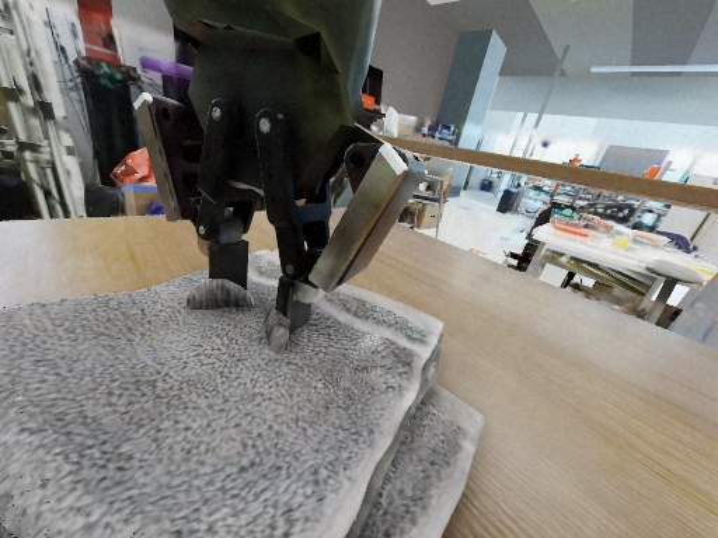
Q: From where this photo was taken, how far away is the spot at pixel [216, 184] in cm?
A: That's 12.3 cm.
Q: What's the camera's distance to the spot at pixel [450, 339] in cm?
A: It's 19.5 cm away.
Q: Tell me the distance from the viewpoint to the spot at pixel [272, 458]. (Unit: cm)
A: Estimated at 8.8 cm.
Q: Which is at a greater distance from the camera, the spot at pixel [610, 181] or the spot at pixel [100, 425]?
A: The farther one is the spot at pixel [610, 181].
Q: Can you tell how far the spot at pixel [218, 336] is from the camera in cm?
A: It's 13.6 cm away.
